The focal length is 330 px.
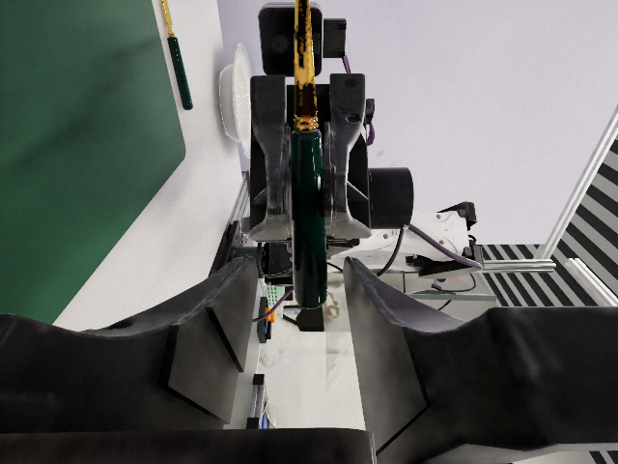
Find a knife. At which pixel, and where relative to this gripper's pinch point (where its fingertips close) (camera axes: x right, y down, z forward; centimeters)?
[177, 64], offset (-15.5, -21.3, 25.5)

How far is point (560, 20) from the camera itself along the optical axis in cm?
67.5

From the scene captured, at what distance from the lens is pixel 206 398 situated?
92 millimetres

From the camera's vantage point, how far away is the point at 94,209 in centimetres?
25.3

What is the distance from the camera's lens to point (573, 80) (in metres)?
0.74

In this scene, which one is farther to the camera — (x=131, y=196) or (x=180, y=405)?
(x=131, y=196)

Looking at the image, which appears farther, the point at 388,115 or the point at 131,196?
the point at 388,115

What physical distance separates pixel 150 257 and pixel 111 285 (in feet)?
0.23

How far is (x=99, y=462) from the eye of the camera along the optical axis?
0.087ft

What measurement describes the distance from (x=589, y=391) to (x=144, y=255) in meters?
0.36

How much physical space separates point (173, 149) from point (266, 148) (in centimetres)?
29.4

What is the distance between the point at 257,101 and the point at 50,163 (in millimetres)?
140

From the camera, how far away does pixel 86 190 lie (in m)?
0.24

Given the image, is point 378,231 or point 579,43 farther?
point 579,43

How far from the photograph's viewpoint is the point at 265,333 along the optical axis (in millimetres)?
1009

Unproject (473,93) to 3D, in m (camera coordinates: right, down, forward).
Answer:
(0.379, -0.319, 0.758)

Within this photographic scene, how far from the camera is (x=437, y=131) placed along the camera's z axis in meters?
0.81

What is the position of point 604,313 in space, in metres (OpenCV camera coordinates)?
(0.031, 0.009, 0.034)
